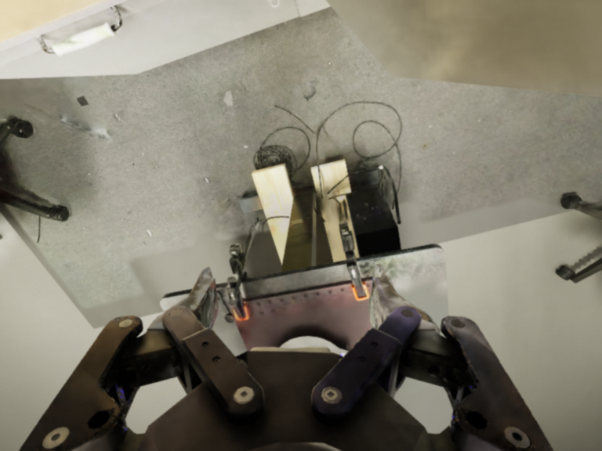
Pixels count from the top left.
Q1. For the point at column 94, row 9, what's the left/right correction for the gripper? [metres]
A1. 0.248 metres left

Q2. Relative to my fingertips, how far to the side is the point at column 359, row 286? [metres]
A2. 0.113 metres right

Q3. remaining fingertip advance to the point at column 359, row 286? [metres]
A3. 0.342 metres

